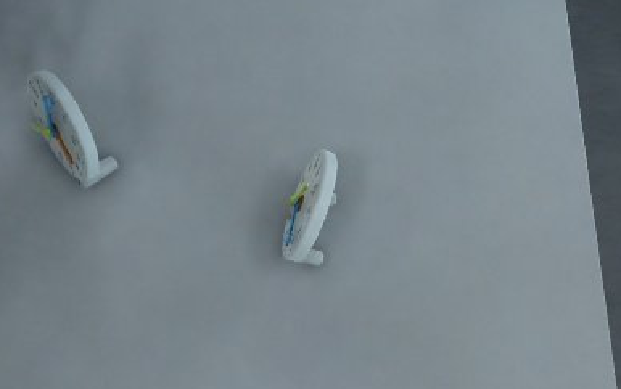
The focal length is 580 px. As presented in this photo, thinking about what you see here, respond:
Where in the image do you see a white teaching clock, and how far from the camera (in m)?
[49,92], 0.474 m

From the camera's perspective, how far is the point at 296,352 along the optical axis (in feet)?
1.525

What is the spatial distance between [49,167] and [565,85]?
495mm

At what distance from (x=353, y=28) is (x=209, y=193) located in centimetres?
22.8

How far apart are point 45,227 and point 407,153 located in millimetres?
331

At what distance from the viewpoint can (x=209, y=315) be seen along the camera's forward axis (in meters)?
0.478

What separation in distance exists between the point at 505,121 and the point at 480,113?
0.083 feet

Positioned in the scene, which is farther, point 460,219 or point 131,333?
point 460,219

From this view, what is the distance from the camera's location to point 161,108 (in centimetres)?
56.6

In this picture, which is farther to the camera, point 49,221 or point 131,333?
point 49,221

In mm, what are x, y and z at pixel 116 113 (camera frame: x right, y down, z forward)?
(-182, -74, 564)

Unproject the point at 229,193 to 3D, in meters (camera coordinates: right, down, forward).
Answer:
(-0.073, 0.001, 0.528)

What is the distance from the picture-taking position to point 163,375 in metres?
0.456

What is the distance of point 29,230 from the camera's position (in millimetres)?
510

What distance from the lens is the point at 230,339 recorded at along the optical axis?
0.469m

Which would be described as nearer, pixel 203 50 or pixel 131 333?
pixel 131 333

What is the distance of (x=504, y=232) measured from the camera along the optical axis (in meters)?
0.514

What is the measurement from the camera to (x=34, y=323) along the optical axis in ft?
1.555
